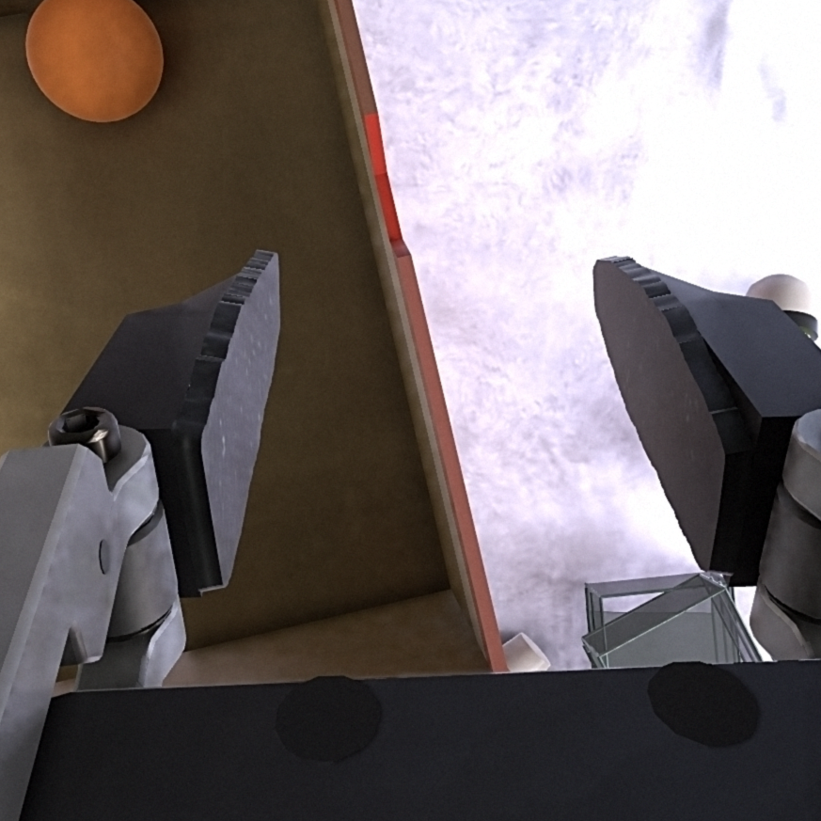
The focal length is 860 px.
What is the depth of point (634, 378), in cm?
11.0
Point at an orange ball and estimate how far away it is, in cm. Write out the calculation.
Location: (83, 61)
Edges: (48, 98), (140, 7)
Apparent size = sqrt((140 - 48)**2 + (98 - 7)**2) = 129 px
Real size ~ 3.9 cm
Depth = focal length * real size / apparent size = 860 * 3.9 / 129 = 26.0 cm
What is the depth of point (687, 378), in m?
0.089
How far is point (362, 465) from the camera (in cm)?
28.1
